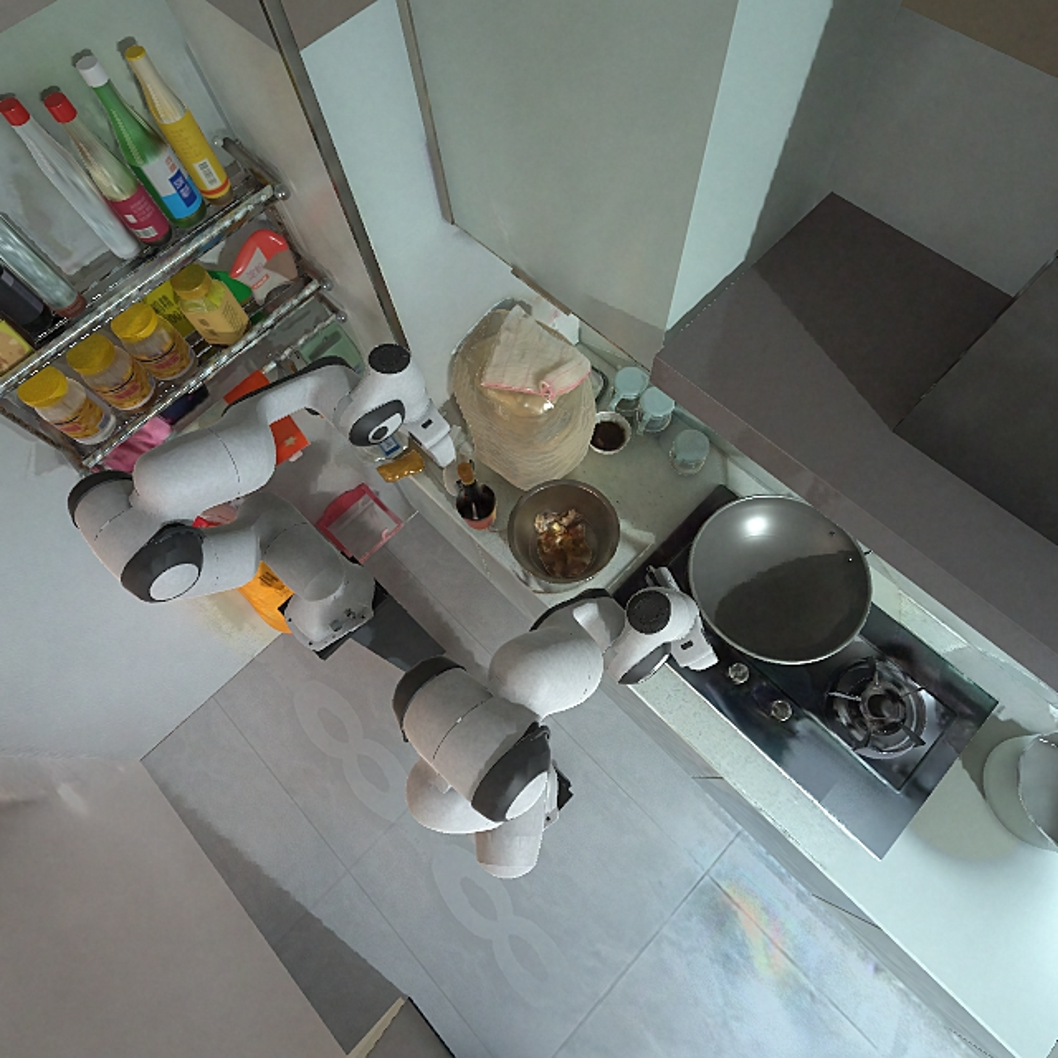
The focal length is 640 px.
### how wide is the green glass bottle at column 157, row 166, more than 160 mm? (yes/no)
No

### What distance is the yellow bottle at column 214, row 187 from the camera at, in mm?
1013 mm

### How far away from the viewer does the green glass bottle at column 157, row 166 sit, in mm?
935 mm

